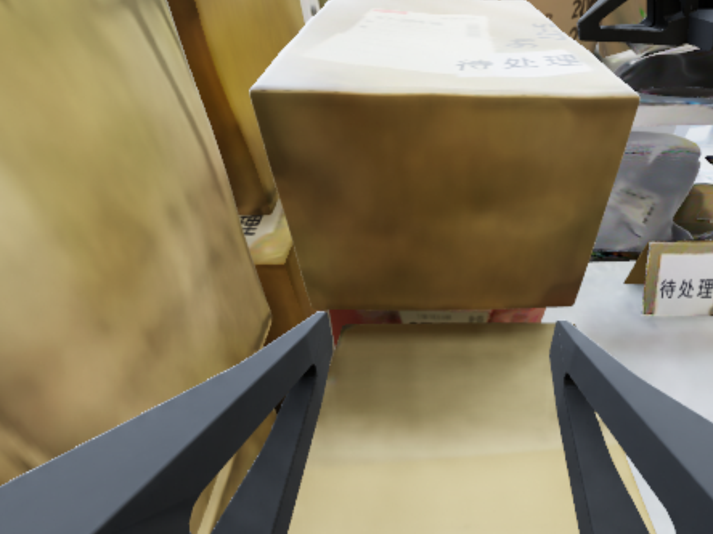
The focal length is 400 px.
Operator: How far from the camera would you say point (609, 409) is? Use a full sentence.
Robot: In this image, the depth of point (609, 409) is roughly 6.8 centimeters.
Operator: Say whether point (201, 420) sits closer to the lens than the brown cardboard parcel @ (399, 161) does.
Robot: Yes
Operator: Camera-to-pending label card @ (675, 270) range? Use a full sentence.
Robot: In this image, the depth of the pending label card @ (675, 270) is roughly 38.7 centimeters.
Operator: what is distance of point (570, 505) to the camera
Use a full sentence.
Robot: In camera coordinates, point (570, 505) has a depth of 14.0 centimeters.
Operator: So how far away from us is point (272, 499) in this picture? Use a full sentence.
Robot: Looking through the camera, point (272, 499) is about 9.6 centimeters away.
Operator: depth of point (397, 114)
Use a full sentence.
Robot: Point (397, 114) appears at a camera distance of 13.7 centimeters.
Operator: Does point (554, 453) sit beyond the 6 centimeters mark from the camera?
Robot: Yes
